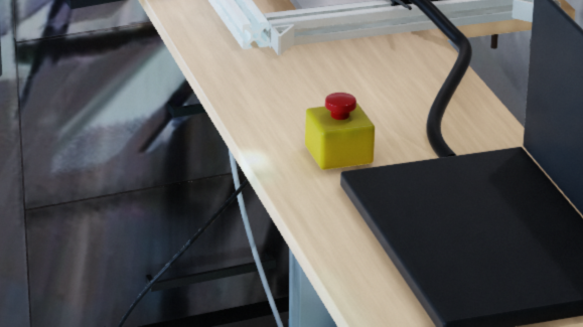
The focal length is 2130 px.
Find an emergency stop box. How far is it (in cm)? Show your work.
Location: (341, 116)
Edges: (339, 92), (339, 167)
Span in the image = 167 − 92 = 75 px
Actual span ≈ 9.3 cm
Depth = focal length × actual span ÷ span in the image = 2130 × 9.3 ÷ 75 = 264.1 cm
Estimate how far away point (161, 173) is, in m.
3.639
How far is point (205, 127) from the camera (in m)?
3.635
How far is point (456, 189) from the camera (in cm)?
255.2
